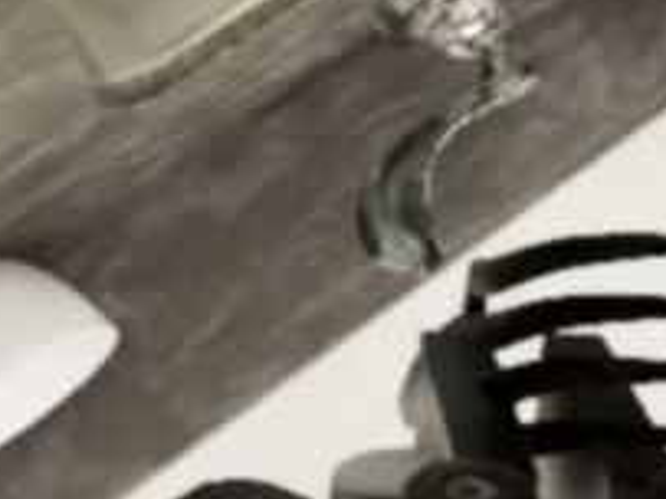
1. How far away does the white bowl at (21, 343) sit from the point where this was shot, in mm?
502 mm
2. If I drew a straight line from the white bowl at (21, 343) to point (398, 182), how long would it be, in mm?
161 mm
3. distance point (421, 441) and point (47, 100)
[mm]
321 mm
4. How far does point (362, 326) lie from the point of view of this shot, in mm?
642 mm
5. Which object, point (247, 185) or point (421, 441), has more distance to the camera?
Point (247, 185)
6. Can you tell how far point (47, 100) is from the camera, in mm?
461 mm
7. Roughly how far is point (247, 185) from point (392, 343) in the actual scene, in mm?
97 mm
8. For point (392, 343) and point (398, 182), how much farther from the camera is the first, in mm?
91 mm
